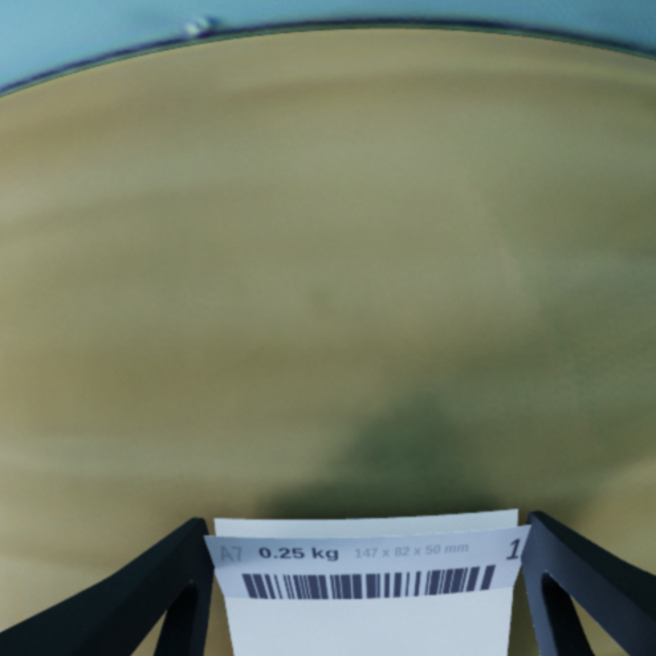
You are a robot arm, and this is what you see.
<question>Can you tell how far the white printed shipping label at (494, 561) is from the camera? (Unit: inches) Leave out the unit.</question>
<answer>4.0</answer>
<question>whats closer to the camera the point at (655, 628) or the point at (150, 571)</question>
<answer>point at (655, 628)</answer>
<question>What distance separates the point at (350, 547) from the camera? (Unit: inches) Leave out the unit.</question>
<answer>3.9</answer>
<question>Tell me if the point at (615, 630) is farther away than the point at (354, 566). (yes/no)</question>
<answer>no</answer>
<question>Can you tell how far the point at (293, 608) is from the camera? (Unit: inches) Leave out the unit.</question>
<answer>4.3</answer>
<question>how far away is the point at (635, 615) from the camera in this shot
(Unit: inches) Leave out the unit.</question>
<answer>2.0</answer>
